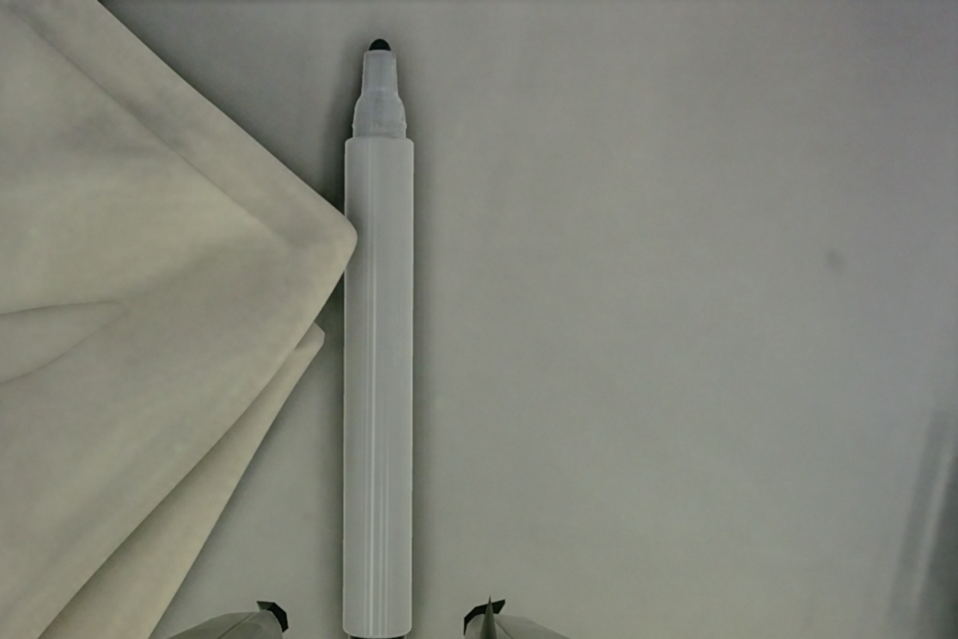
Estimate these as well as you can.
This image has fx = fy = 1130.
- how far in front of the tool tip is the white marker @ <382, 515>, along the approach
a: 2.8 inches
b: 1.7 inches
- b
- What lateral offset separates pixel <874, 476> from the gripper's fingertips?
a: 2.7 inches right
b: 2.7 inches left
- a
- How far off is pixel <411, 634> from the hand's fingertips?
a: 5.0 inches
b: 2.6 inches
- b
